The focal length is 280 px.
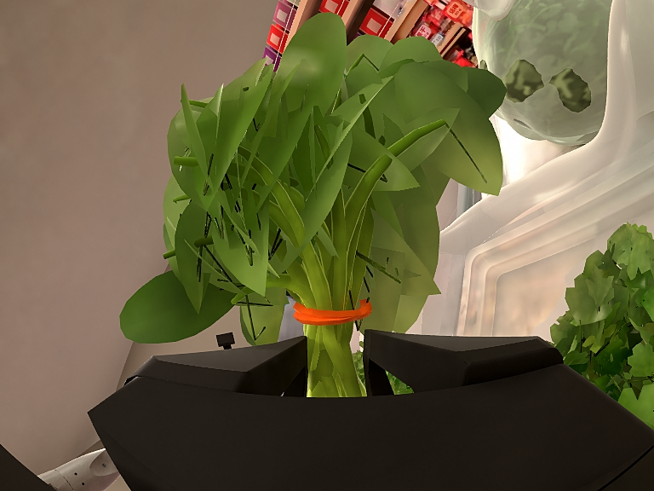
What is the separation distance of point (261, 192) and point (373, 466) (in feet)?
0.242

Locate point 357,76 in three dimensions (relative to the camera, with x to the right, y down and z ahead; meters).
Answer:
(0.013, -0.074, 0.109)

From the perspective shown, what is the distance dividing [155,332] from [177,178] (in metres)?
0.059

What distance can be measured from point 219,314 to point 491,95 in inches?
5.61

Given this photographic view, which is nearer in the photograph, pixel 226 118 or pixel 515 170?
pixel 226 118

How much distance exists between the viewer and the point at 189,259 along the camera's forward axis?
8.7cm

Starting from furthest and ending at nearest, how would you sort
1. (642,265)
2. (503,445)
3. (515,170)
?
(515,170), (642,265), (503,445)

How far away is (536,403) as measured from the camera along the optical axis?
2.5 cm

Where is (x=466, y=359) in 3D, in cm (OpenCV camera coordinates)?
(1.8, 1.5, 3.2)

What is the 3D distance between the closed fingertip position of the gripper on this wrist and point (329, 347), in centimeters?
1.1

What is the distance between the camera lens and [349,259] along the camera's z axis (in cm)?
10.0

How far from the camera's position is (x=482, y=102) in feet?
0.312

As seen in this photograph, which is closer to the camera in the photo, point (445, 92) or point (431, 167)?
point (445, 92)

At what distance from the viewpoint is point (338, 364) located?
0.099 meters

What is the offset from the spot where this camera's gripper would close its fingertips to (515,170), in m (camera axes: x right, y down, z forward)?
(0.299, -0.162, 0.268)

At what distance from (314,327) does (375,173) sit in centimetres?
5.7

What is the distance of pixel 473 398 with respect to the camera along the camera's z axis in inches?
1.12

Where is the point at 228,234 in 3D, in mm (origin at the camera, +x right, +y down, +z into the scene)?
(-32, -3, 88)

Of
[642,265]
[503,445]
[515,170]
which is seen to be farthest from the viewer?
[515,170]

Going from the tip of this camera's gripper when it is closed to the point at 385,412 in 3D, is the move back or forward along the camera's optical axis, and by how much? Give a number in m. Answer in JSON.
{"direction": "back", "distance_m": 0.080}

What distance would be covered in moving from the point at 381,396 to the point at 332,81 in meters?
0.086

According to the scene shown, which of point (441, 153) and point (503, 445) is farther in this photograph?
point (441, 153)

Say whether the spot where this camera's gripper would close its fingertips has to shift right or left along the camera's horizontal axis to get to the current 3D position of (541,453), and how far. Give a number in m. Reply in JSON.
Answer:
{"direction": "right", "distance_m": 0.018}

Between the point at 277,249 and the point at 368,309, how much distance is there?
3.9 centimetres

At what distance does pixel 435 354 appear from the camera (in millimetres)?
41

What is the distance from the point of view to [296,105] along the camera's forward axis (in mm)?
88

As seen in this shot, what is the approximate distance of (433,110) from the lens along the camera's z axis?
0.089m
